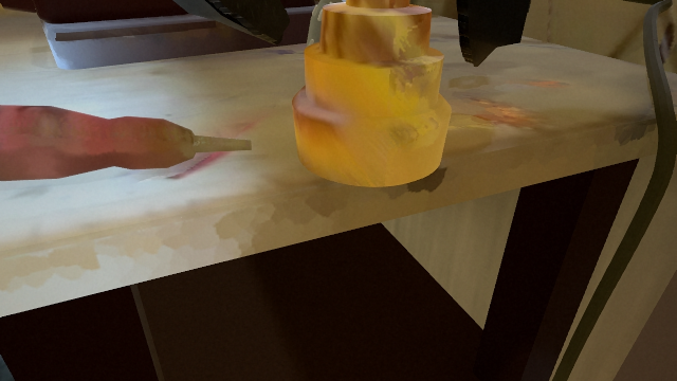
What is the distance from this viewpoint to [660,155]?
182 mm

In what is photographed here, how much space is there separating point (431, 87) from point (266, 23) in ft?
0.18

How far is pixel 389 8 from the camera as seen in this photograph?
0.405 feet

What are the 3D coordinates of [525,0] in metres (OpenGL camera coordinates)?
(0.034, 0.034, -0.078)

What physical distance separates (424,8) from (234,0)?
0.06 meters

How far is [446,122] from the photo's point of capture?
5.44 inches

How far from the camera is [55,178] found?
134mm

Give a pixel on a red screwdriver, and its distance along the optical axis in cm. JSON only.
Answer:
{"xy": [31, 153], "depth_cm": 12.4}

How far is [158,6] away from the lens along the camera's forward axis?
0.886 ft

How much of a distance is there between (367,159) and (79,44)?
20.5 centimetres

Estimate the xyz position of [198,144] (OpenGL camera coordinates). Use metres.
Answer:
(-0.046, 0.015, -0.142)

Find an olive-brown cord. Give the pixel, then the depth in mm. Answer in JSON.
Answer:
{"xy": [638, 221], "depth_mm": 194}

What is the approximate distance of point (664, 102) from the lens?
0.19 meters

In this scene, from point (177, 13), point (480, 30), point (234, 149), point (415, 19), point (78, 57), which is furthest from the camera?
point (177, 13)

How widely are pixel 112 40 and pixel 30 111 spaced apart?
0.482ft

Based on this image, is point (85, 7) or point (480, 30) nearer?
point (480, 30)

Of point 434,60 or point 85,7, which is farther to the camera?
point 85,7

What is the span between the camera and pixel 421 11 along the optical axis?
0.13m

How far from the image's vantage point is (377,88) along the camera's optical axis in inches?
4.85
